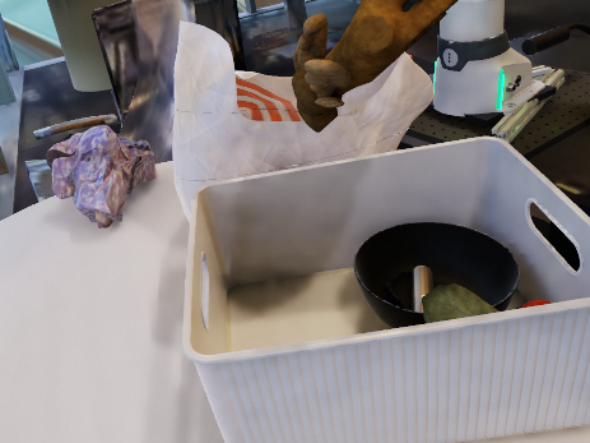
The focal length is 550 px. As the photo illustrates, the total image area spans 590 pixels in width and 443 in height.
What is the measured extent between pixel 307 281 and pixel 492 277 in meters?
0.229

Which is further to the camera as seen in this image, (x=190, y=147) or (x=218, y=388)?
(x=190, y=147)

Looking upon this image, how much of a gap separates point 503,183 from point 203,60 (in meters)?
0.396

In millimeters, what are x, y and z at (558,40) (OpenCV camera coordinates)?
(535, -373, 1170)

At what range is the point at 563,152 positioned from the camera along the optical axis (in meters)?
0.994

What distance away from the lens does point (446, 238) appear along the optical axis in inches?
29.27

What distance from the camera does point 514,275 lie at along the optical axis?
65.9 cm

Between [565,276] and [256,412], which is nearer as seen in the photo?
[256,412]

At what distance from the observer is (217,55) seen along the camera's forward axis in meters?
0.653

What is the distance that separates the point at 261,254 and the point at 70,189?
0.425 metres

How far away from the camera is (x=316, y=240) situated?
0.753 m

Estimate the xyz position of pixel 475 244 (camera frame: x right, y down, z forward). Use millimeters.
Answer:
(221, 26, 723)

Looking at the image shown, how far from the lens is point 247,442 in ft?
1.728

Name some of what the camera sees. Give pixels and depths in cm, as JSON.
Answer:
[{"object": "small torch", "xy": [426, 276], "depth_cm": 71.3}, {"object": "brown soft toy", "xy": [323, 81], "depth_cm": 50.3}, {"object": "purple material", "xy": [110, 172], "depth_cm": 95.5}, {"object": "storage box", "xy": [289, 350], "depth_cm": 45.5}]

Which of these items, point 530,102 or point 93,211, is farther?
point 530,102

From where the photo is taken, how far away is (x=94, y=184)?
927 mm

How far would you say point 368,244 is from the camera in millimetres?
727

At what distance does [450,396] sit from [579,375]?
0.358 ft
